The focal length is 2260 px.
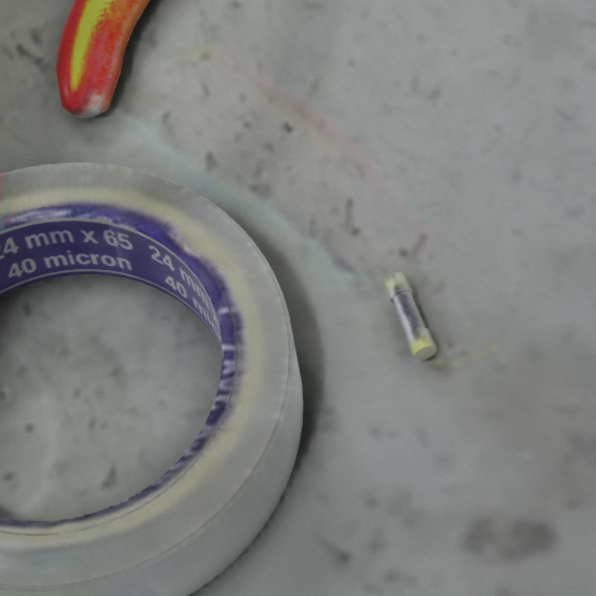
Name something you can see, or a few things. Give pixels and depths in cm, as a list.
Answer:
- clear tape roll (149, 216): 49.7 cm
- small fuse (418, 343): 49.7 cm

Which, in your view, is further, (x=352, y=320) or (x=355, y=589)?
(x=352, y=320)

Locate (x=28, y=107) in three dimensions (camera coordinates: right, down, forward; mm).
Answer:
(-65, -46, 546)

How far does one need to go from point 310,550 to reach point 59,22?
0.507 feet

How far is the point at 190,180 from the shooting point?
0.532 m

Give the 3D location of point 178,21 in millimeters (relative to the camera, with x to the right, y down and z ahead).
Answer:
(-29, -68, 554)

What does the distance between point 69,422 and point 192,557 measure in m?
0.054

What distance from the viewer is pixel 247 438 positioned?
46.9cm

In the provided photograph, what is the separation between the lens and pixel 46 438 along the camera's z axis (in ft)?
1.649

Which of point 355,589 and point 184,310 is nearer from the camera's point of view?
point 355,589

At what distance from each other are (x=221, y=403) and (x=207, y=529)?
2.8cm

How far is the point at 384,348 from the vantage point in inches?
19.93

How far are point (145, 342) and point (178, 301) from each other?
12 mm

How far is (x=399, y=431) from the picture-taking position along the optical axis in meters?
0.496

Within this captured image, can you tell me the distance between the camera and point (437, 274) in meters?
0.514

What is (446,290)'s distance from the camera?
512mm

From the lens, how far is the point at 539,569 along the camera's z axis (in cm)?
47.8

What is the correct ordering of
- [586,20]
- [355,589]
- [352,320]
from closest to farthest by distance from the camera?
[355,589]
[352,320]
[586,20]
